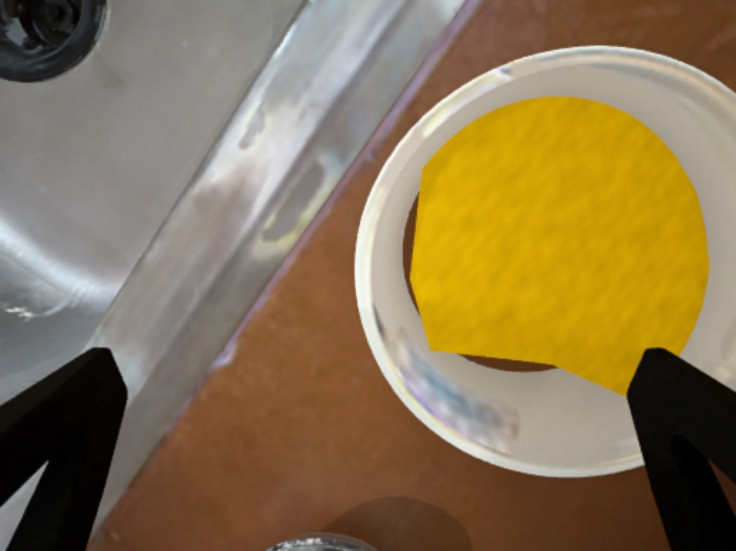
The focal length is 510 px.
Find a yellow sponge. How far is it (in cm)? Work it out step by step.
Position in the image: (550, 192)
Edge pixels: (533, 361), (594, 101)
Size in the image = √((594 - 533)² + (361 - 101)²) = 267 px
True size ≈ 7.8 cm
Distance = focal length × true size / size in the image = 510 × 7.8 / 267 = 14.9 cm
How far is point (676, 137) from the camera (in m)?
0.147
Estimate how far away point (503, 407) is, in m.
0.166
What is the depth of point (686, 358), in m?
0.156
